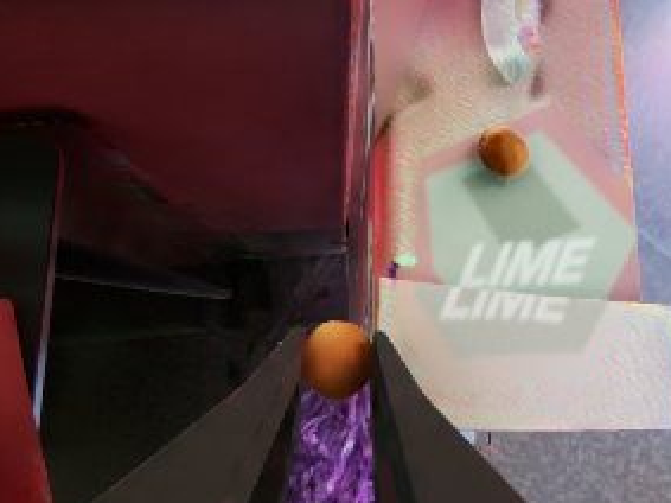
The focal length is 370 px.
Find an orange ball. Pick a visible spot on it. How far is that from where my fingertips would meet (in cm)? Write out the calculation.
Where the fingertips would meet: pixel (339, 347), depth ≈ 10.8 cm
Orange ball: pixel (333, 378), depth ≈ 9.9 cm
Ahead = object depth − fingertip depth = 9.9 − 10.8 = -0.9 cm
Right of the fingertips ≈ -0.1 cm
Down from the fingertips ≈ 0.6 cm
Distance = √(ahead² + right² + down²) = √((-0.9)² + (-0.1)² + 0.6²) = 1.1 cm
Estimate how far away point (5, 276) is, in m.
0.234
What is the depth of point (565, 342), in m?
0.131
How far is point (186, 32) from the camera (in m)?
0.207
